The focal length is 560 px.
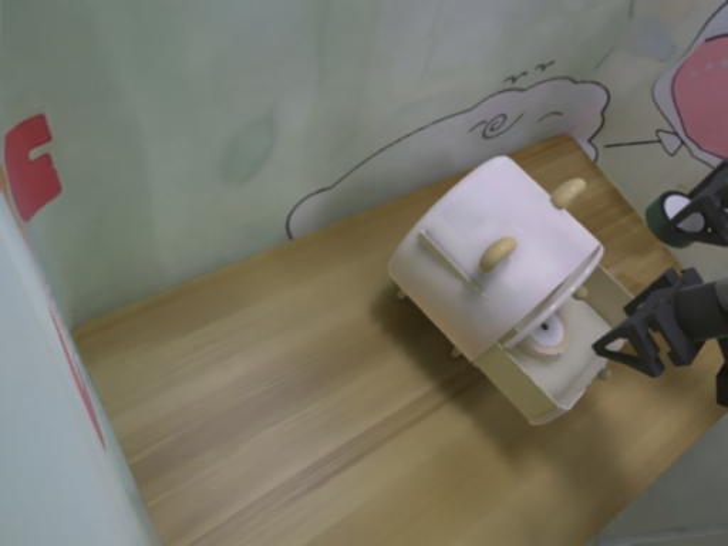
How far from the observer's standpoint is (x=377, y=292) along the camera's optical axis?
2.788 feet

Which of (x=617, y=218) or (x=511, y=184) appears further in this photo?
(x=617, y=218)

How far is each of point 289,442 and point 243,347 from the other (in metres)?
0.139

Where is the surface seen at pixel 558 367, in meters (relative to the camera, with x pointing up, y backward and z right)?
(-0.128, -0.761, 0.263)

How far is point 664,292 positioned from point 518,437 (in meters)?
0.309

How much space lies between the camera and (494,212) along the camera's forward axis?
66.3 cm

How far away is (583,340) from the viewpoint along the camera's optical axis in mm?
792

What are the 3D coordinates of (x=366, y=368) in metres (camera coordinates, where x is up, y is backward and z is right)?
(-0.134, -0.783, 0.003)

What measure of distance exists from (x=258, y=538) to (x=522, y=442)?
1.256 feet

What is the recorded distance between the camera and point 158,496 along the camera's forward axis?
2.085 ft

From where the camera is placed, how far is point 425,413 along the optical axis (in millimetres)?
776

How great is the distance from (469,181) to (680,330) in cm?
27.8

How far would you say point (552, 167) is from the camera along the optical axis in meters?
1.103

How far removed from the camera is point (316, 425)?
0.725 meters

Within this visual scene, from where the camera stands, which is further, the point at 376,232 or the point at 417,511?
the point at 376,232

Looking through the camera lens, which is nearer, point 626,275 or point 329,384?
point 329,384

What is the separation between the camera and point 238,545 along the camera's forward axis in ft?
2.081
